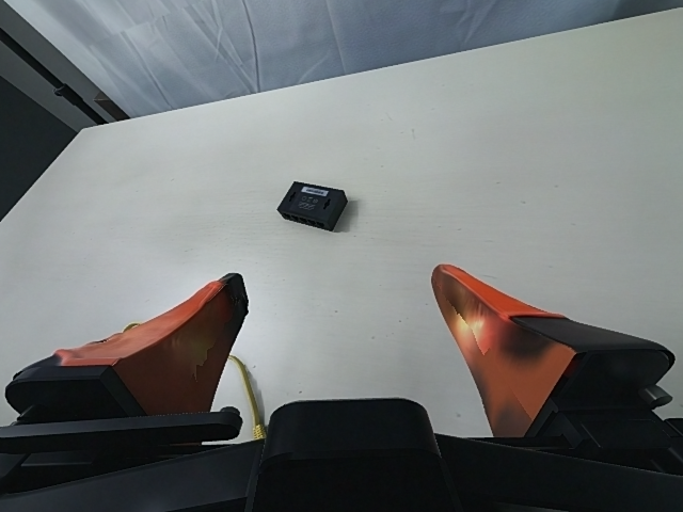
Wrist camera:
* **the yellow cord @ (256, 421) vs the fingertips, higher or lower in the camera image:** Lower.
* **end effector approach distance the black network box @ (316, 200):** 22 cm.
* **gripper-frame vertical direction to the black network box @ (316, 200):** Down.
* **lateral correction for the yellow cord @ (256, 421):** Left.
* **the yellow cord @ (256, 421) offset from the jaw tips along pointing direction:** 3 cm.
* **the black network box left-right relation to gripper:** Left.
